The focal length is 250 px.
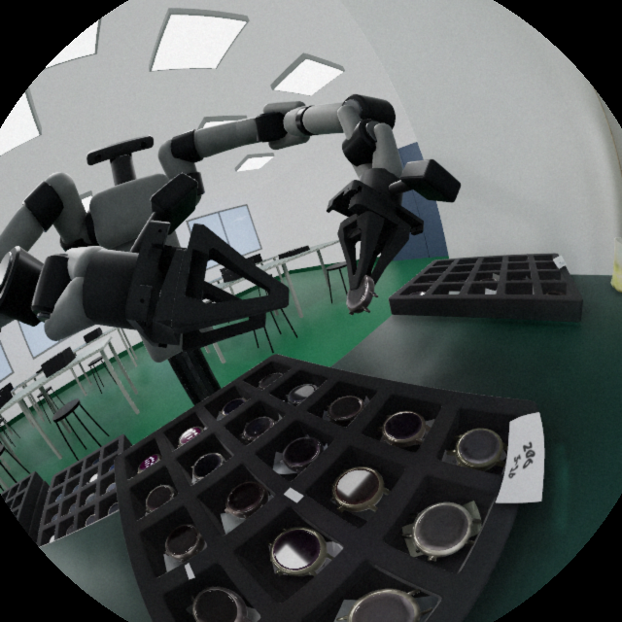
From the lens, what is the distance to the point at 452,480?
0.118m

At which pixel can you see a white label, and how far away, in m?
(524, 447), 0.105 m

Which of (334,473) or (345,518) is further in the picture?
(334,473)

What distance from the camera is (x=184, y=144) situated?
1.427ft

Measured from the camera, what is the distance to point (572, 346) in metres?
0.190

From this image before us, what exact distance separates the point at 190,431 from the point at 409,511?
10.87 inches

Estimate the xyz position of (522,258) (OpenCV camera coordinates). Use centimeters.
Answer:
(52.3, -13.1, 44.9)

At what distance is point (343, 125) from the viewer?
0.260 metres

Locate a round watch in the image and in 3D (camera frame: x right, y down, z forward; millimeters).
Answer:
(353, 496), at (31, 136, 146)

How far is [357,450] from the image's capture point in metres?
0.181

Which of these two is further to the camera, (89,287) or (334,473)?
(334,473)

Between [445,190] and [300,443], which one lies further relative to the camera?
[300,443]

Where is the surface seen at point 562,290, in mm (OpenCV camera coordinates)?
(433, -36, 271)

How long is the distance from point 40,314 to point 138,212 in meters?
0.383

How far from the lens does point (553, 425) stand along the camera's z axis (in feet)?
0.429

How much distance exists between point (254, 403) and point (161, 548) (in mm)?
204

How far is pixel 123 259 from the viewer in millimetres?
133

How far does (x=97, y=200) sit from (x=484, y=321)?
2.498 ft

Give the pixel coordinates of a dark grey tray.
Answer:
[511,302]

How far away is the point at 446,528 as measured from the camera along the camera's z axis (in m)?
0.095
